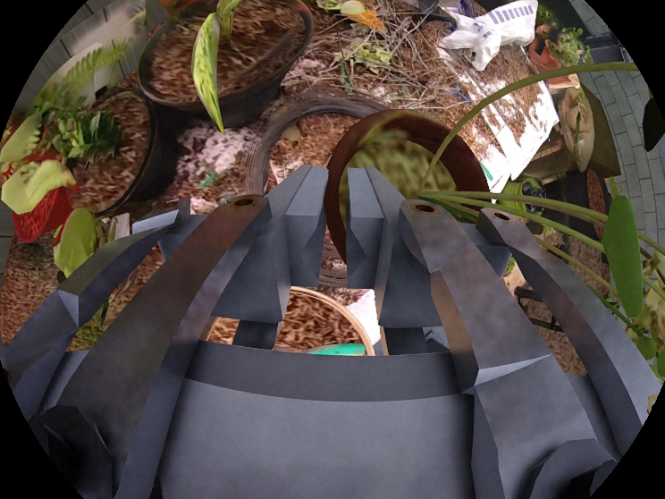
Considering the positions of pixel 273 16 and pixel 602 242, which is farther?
pixel 273 16

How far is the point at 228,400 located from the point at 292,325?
0.712 ft

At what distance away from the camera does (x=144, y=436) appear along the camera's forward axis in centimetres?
1.0

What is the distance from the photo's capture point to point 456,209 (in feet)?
0.33

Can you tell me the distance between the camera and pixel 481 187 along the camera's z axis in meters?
0.12

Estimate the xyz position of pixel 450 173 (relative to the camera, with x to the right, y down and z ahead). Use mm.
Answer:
(72, -47, 132)

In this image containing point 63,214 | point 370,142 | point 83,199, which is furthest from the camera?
point 63,214

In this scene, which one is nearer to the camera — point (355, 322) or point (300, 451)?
point (300, 451)

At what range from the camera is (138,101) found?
0.725 ft

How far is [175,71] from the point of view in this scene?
0.20m

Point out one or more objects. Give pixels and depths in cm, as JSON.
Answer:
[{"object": "wire coil", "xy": [280, 118], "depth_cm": 33.5}, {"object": "black plant pot", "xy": [122, 140], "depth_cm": 22.0}, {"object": "white plastic bag", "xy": [474, 34], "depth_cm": 33.8}]

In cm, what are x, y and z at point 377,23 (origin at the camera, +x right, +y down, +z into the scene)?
(8.9, -45.5, 33.5)

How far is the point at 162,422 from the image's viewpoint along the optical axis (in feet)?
0.04

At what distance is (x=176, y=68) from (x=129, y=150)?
0.12 meters

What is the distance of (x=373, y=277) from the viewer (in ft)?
0.21

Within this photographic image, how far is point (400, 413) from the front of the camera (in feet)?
0.06

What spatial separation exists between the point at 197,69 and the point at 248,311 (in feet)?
0.55
